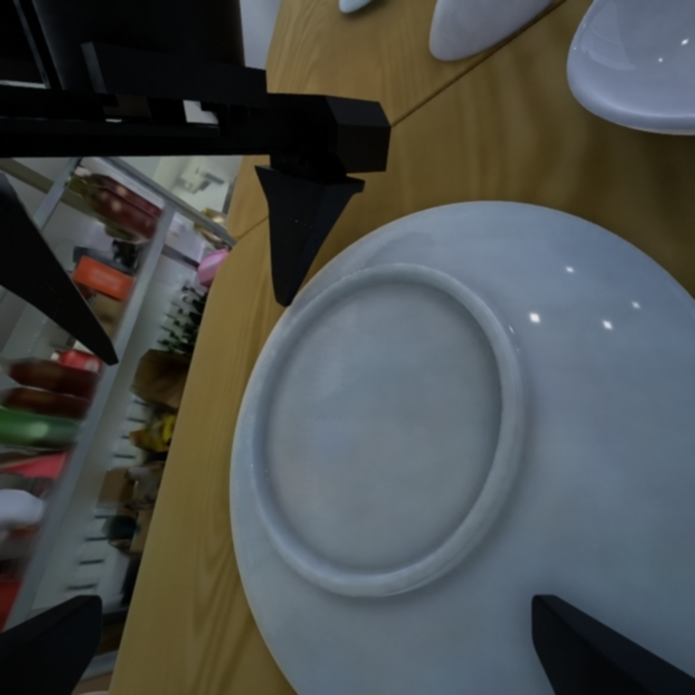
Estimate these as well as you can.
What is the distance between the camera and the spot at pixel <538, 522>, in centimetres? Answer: roughly 8 cm
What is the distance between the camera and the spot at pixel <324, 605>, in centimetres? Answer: roughly 11 cm
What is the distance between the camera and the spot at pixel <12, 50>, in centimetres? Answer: roughly 11 cm
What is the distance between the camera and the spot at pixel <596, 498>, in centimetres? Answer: roughly 8 cm
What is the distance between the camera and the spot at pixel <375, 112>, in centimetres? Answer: roughly 15 cm
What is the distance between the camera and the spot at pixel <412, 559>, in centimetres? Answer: roughly 9 cm
